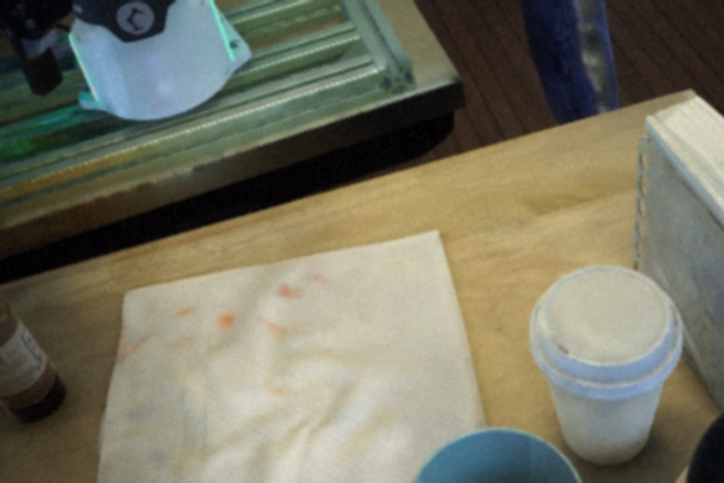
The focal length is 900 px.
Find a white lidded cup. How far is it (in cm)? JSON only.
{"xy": [607, 351], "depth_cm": 50.6}
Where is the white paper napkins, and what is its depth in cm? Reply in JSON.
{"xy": [713, 148], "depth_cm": 53.3}
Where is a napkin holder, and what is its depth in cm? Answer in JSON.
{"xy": [679, 237], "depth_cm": 57.6}
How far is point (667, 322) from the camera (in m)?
0.511
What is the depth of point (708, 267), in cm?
54.9
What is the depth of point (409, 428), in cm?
62.3
